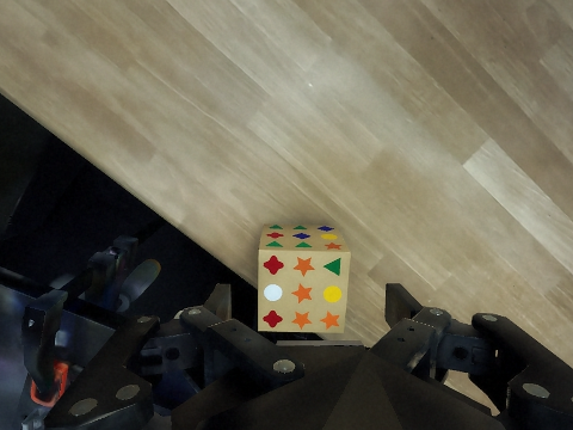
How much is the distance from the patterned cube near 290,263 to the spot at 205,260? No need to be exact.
89 cm.
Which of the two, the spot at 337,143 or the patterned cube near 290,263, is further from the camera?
The spot at 337,143.
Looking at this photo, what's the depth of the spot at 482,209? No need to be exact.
24 cm.
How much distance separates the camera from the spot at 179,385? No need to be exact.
28 cm.
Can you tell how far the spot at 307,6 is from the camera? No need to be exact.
21 cm.
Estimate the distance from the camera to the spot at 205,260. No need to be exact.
104 cm.
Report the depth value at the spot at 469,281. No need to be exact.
26 cm.
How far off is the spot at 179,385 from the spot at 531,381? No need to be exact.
27 cm.
